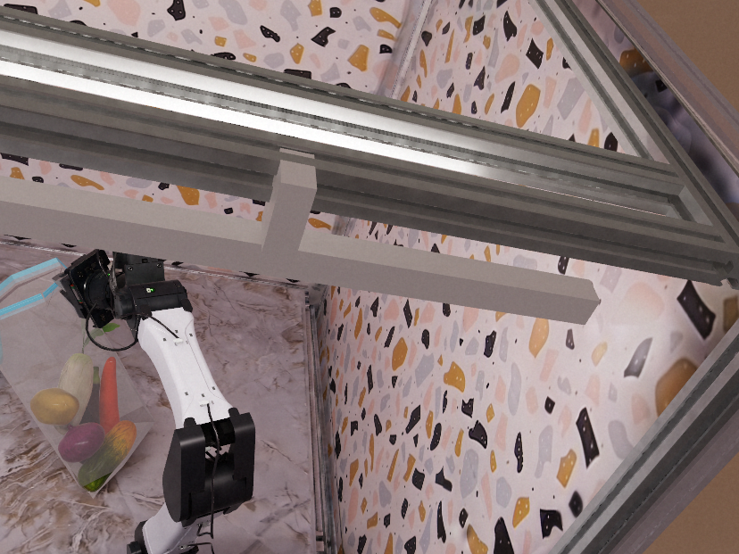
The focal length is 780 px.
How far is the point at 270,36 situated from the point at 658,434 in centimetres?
110.3

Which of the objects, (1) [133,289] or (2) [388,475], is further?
(2) [388,475]

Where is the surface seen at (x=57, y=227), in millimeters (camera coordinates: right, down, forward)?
(-172, -28, 436)

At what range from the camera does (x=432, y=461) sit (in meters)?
1.114

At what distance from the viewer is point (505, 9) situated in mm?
1131

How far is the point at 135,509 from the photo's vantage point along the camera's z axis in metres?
1.304

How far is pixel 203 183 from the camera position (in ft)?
1.448

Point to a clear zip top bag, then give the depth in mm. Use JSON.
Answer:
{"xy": [52, 403], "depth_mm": 1199}

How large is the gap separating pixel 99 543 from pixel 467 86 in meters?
0.928

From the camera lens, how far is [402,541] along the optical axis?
3.787ft

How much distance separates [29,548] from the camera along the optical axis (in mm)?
1210

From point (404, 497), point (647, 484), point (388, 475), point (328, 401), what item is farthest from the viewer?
point (328, 401)

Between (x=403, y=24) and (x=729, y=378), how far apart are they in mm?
1082

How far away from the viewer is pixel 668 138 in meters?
0.640

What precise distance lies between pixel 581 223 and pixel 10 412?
119.4 cm

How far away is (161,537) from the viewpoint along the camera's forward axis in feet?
3.457

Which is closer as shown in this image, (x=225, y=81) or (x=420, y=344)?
(x=225, y=81)

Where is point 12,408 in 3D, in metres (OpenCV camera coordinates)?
(-0.621, 0.228, 1.381)
